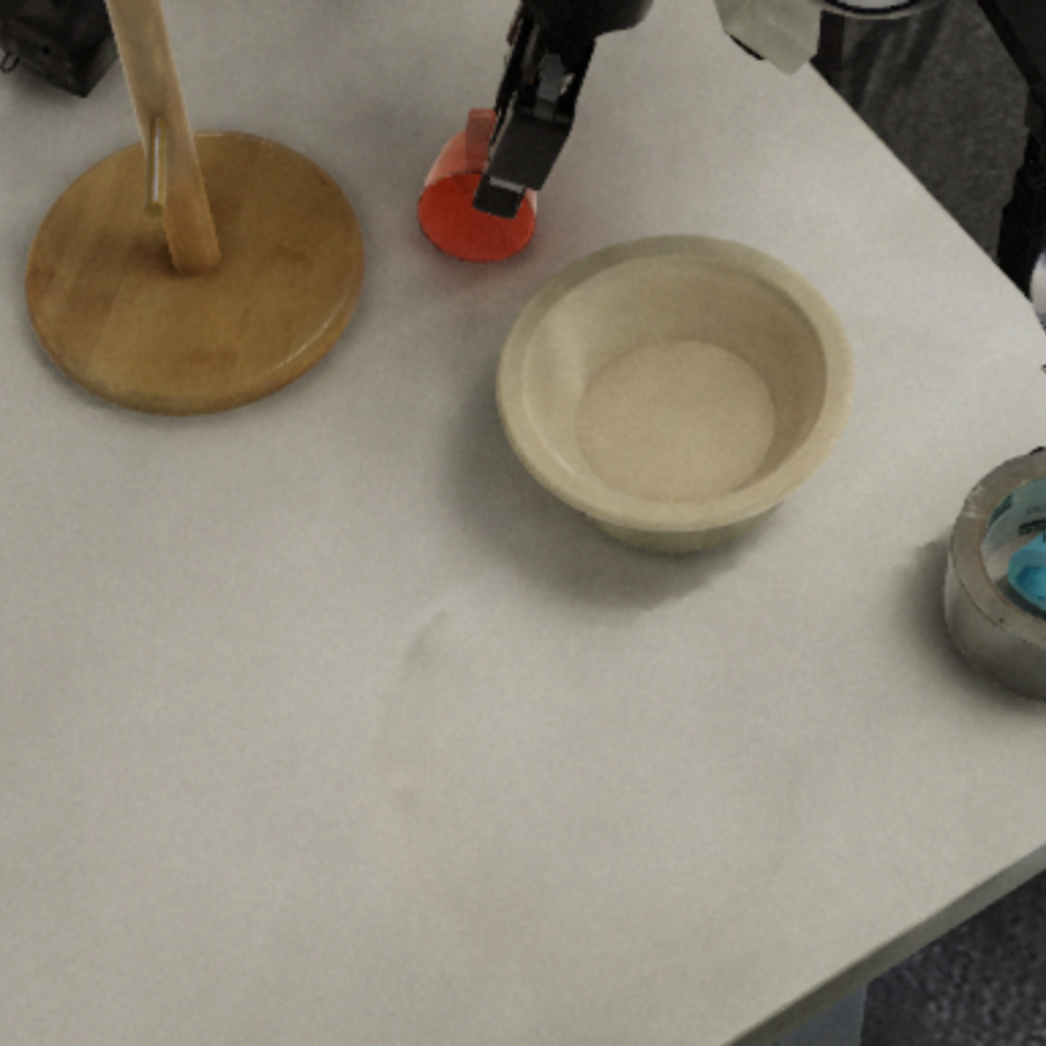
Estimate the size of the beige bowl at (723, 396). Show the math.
Actual size ≈ 15.9 cm
Edges: (496, 382), (855, 382)
Apparent size = 855 − 496 = 359 px
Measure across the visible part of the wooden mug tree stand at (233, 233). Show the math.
Actual size ≈ 15.7 cm
Edges: (70, 182), (364, 274)
Apparent size = √((364 − 70)² + (274 − 182)²) = 308 px
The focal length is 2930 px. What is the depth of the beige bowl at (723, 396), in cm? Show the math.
Distance from the camera = focal length × actual size / apparent size = 2930 × 15.9 / 359 = 129.8 cm
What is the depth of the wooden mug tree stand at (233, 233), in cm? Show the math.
Distance from the camera = focal length × actual size / apparent size = 2930 × 15.7 / 308 = 149.4 cm
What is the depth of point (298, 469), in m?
1.364
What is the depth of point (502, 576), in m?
1.328
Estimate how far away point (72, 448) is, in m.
1.378
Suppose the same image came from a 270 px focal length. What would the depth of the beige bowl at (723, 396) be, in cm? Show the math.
Distance from the camera = focal length × actual size / apparent size = 270 × 15.9 / 359 = 12.0 cm
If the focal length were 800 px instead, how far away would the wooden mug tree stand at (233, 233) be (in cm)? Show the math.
Distance from the camera = focal length × actual size / apparent size = 800 × 15.7 / 308 = 40.8 cm
